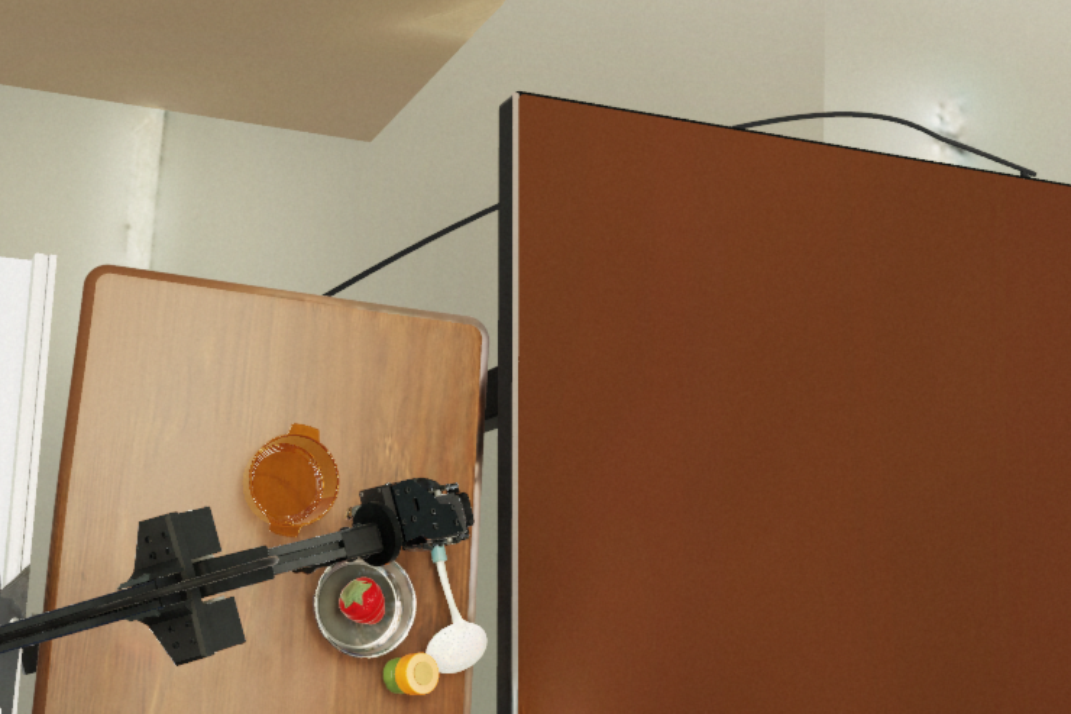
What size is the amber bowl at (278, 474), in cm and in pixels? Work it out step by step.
True size ≈ 8.8 cm
Edges: (252, 511), (330, 453)
Apparent size = √((330 − 252)² + (511 − 453)²) = 97 px
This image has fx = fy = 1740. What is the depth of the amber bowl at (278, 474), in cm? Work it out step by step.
Distance = focal length × true size ÷ apparent size = 1740 × 8.8 ÷ 97 = 157.9 cm
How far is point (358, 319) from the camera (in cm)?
165.5
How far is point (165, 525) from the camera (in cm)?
123.1
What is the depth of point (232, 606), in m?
1.256
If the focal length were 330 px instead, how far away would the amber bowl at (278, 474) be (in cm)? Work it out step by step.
Distance = focal length × true size ÷ apparent size = 330 × 8.8 ÷ 97 = 29.9 cm
